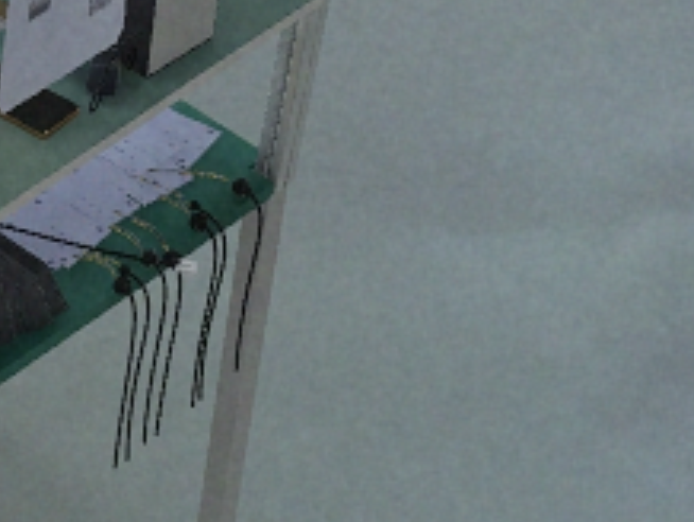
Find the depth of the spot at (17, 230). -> Looks like 4.44 m.
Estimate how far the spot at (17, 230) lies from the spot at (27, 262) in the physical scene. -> Close to 0.13 m.
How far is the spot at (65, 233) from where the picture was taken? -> Its depth is about 4.52 m.
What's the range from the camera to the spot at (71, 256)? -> Close to 4.49 m.
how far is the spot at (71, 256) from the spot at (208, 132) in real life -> ~0.33 m
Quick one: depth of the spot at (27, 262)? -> Maybe 4.32 m.
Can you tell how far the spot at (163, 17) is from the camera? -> Its depth is about 4.18 m.
